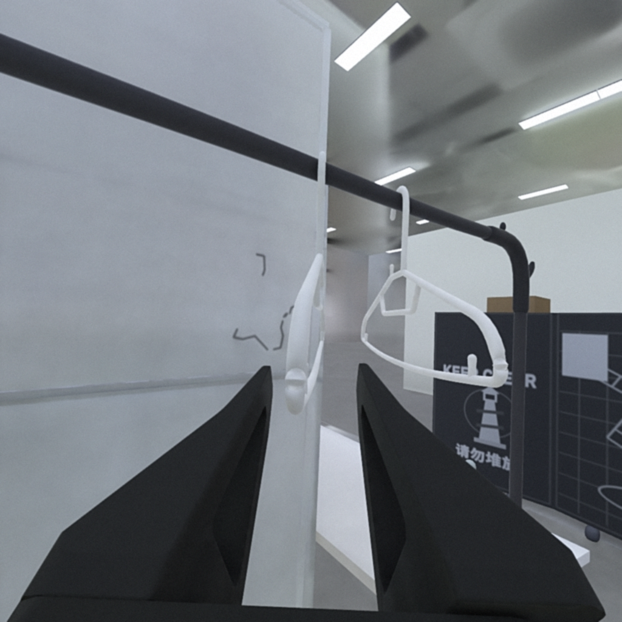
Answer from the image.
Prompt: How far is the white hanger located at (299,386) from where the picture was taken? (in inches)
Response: about 4.1in

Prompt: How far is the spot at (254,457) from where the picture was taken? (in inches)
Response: about 4.0in

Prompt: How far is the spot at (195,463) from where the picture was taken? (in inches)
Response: about 2.5in

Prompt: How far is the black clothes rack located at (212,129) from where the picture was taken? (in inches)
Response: about 9.0in

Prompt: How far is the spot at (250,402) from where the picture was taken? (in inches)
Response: about 3.5in

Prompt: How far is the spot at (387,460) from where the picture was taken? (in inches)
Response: about 2.8in

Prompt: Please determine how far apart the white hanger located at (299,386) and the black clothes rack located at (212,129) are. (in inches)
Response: about 8.4in

